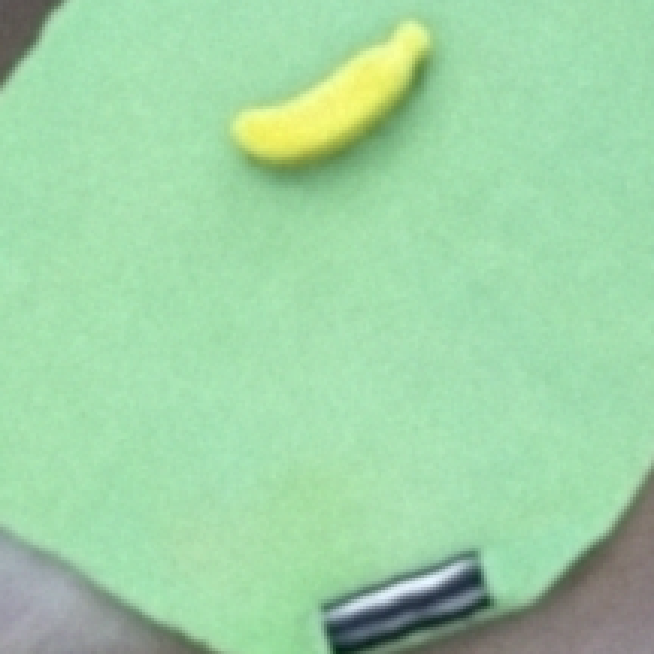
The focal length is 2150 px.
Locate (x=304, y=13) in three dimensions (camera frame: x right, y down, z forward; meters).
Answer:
(-0.008, -0.112, 0.763)

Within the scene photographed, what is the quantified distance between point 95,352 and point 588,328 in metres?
0.167

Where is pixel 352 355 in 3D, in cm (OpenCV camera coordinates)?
(0.8, 0.9, 67.9)

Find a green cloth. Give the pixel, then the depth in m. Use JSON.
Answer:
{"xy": [28, 325], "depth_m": 0.730}

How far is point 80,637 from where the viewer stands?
0.661 m

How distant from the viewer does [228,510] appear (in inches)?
26.16

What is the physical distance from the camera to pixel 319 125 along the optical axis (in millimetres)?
711

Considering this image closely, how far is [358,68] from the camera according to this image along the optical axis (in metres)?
0.713

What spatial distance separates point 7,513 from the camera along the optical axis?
69.2 centimetres

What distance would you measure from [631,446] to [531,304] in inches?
2.42

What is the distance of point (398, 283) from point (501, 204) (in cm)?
4.2

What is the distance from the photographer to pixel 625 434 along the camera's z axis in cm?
63.3

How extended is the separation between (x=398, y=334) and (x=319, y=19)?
0.460 feet

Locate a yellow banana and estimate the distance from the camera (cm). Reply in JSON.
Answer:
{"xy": [358, 113], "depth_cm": 71.1}

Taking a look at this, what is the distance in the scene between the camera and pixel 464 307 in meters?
0.675

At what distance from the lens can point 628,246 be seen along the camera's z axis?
0.667 meters
